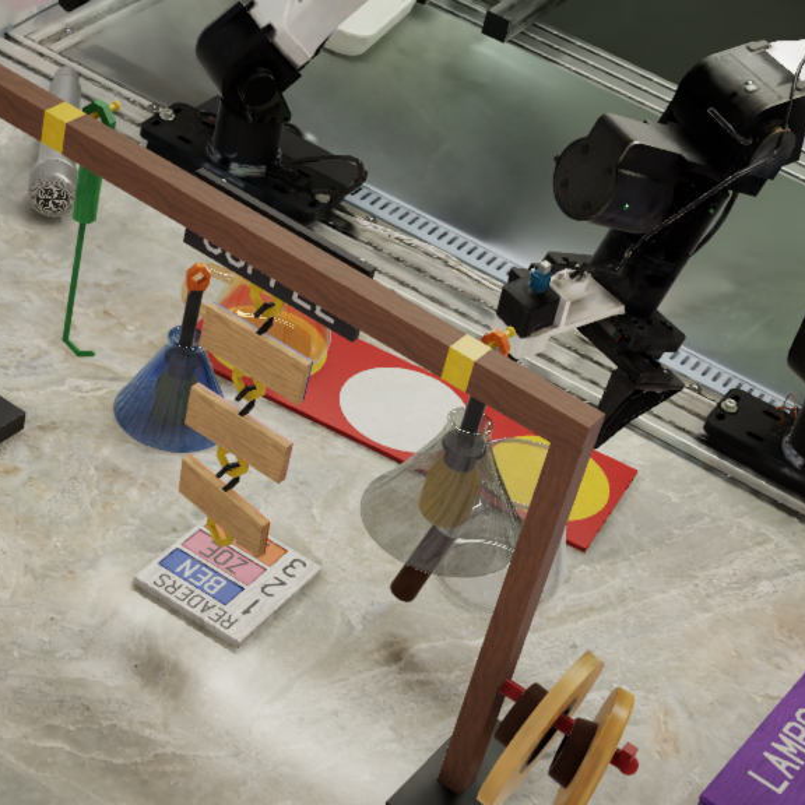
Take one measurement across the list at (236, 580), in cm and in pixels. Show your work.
Real size ≈ 9.8 cm
Edge pixels: (175, 542), (282, 609)
Size in pixels = √((282 - 175)² + (609 - 542)²) = 126 px
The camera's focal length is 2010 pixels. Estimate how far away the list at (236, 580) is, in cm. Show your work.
Depth = focal length · real size / size in pixels = 2010 · 9.8 / 126 = 156.3 cm
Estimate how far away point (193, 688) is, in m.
1.405
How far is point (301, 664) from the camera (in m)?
1.446
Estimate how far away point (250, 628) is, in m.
1.453
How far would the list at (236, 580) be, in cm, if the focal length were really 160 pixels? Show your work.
Depth = focal length · real size / size in pixels = 160 · 9.8 / 126 = 12.4 cm
